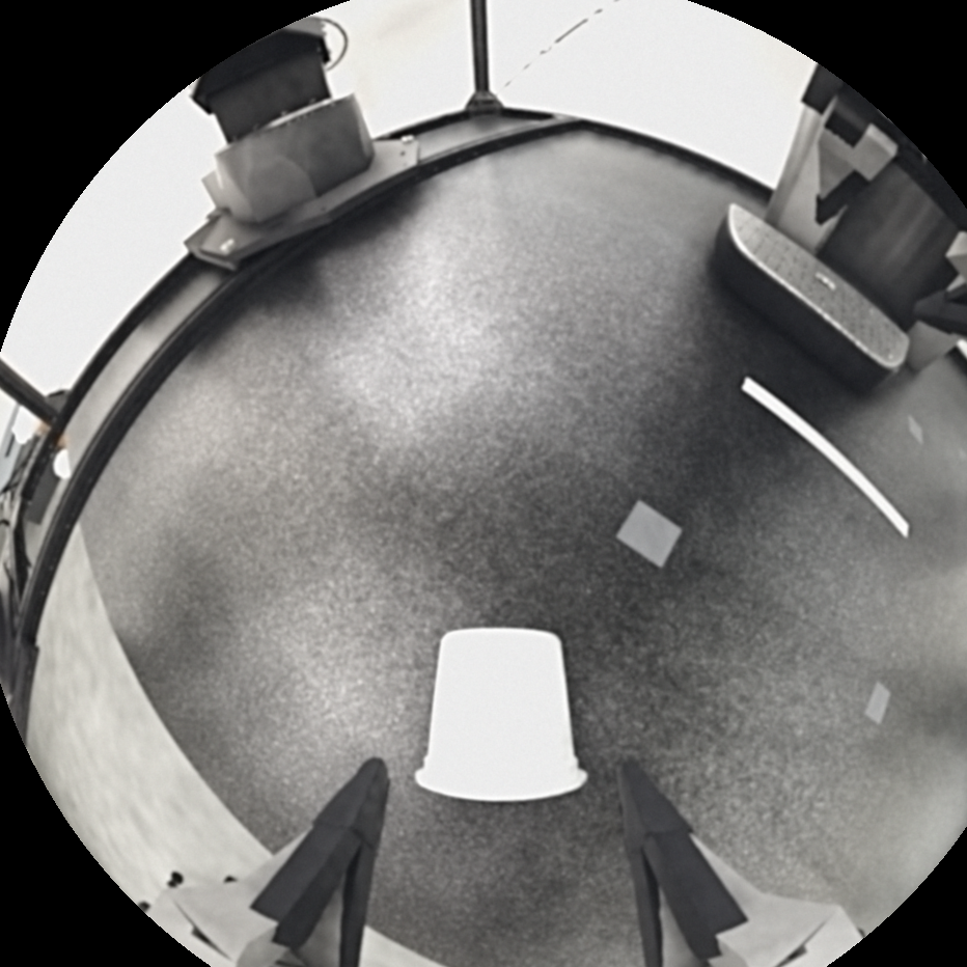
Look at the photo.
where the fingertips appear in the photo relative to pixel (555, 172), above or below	Below.
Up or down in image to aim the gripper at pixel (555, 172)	Up.
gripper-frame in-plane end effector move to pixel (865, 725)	Right: 18.6 cm and down: 3.2 cm.
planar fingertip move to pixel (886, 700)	Right: 20.7 cm and down: 2.5 cm.
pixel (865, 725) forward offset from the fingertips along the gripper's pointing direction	0.9 cm.
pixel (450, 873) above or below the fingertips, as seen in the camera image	Below.
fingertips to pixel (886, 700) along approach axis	1.4 cm.
